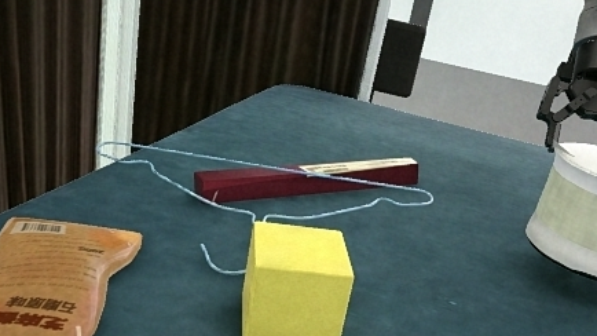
The Euclidean distance from the surface at column 205, row 194 to the yellow cube at column 300, row 294 measures 10.0 inches.
The Euclidean distance from the orange spout pouch at column 39, row 318 to the surface at column 495, row 132 measures 85.8 inches.
The Euclidean distance from the surface at column 491, row 222 to the surface at column 7, row 298 measures 21.7 inches.
The Euclidean distance from the surface at column 103, row 17 to the surface at column 589, row 226 measures 25.6 inches.
